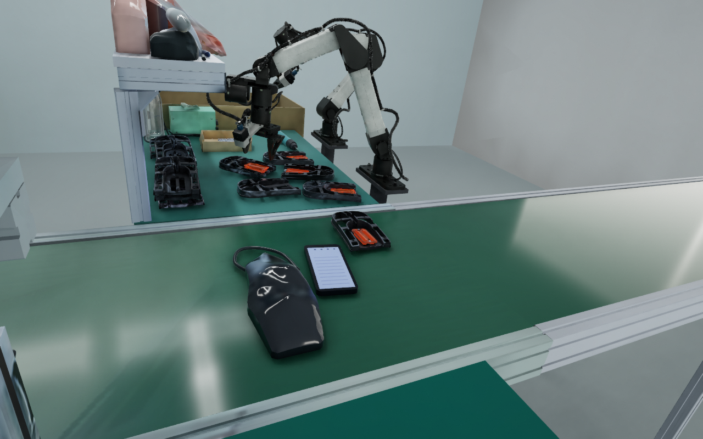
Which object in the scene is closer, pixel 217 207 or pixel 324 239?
pixel 324 239

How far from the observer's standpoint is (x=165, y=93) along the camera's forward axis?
1.879 meters

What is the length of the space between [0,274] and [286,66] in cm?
77.9

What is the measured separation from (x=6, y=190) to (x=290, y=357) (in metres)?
0.442

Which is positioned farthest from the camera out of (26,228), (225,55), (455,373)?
(225,55)

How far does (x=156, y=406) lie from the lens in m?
0.517

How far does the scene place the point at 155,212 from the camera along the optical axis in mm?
967

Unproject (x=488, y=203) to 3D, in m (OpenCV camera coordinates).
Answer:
(0.420, -0.048, 1.268)

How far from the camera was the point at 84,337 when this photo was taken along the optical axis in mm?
608

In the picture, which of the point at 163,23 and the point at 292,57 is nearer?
the point at 163,23

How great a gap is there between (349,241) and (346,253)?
0.029 m

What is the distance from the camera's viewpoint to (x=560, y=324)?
747 millimetres

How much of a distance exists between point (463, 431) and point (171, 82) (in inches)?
31.24

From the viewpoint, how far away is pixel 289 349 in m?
0.609

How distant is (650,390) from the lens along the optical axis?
5.946 ft

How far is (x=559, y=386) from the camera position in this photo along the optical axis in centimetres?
177.5

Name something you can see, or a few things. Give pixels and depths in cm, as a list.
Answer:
- aluminium shelf rack (210,71): 84.1 cm
- dark grey rounded block (174,48): 80.1 cm
- phone (335,266): 82.9 cm

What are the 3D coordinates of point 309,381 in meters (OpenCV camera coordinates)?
(-0.059, 0.226, 0.578)
